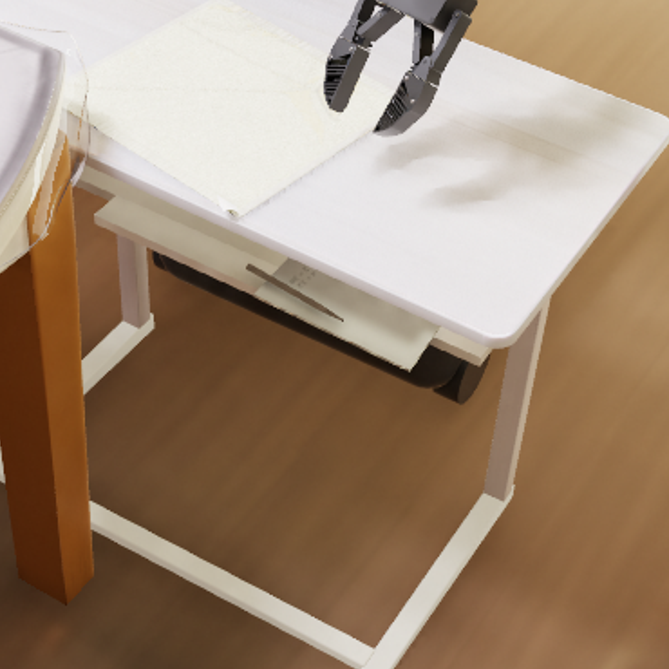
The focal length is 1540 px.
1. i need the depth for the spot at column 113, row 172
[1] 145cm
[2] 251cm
1
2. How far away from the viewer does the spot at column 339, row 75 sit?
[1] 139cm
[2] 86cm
1
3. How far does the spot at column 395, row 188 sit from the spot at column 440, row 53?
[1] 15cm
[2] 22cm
1
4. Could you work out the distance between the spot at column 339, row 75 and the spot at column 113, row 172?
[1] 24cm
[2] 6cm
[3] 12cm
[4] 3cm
1
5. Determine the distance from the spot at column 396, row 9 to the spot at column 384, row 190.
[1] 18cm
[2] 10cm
1
